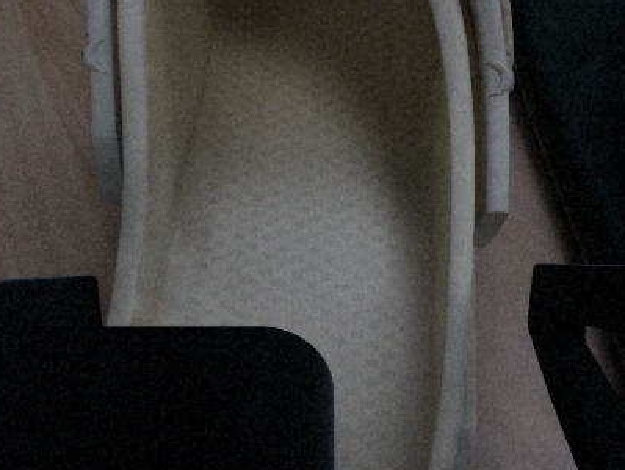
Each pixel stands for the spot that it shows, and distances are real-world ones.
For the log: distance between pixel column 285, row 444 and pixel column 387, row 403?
roughly 11.1 centimetres

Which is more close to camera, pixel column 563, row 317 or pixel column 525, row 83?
pixel column 563, row 317

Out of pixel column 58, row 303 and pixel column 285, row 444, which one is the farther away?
pixel column 58, row 303

